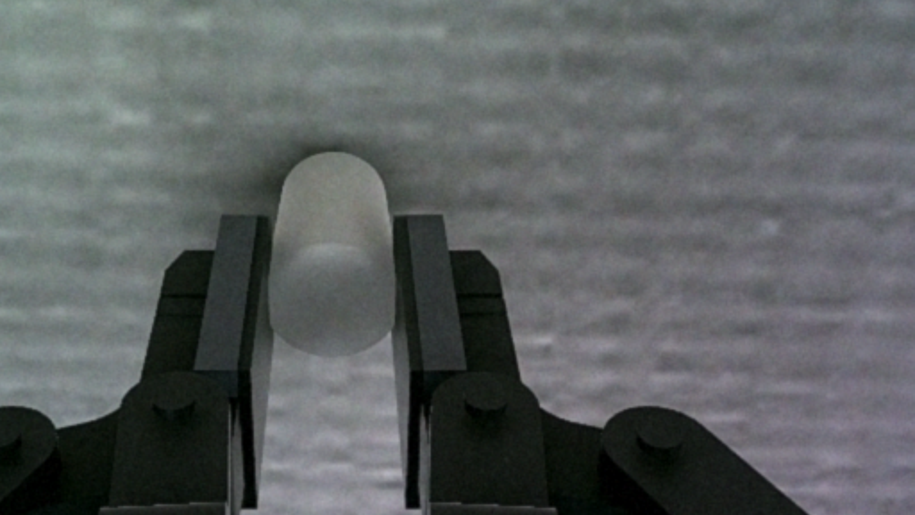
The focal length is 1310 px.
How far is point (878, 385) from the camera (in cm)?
23.0
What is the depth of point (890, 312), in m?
0.222
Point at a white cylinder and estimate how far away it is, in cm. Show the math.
Position in the image: (345, 295)
Opposite edges: (271, 254), (392, 254)
Size in the image = 392 − 271 = 121 px
True size ≈ 1.7 cm
Depth = focal length × true size ÷ size in the image = 1310 × 1.7 ÷ 121 = 18.4 cm
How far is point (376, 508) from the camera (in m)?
0.246
